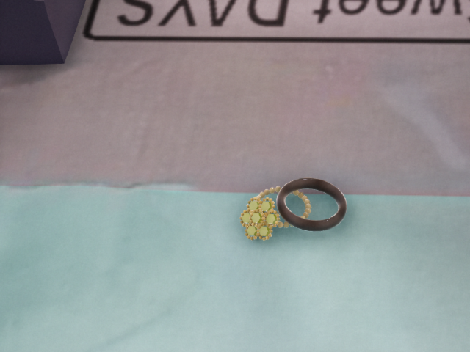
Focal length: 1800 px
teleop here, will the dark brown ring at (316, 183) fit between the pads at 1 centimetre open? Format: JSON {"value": false}
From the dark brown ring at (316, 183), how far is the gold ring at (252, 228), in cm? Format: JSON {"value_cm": 2.6}
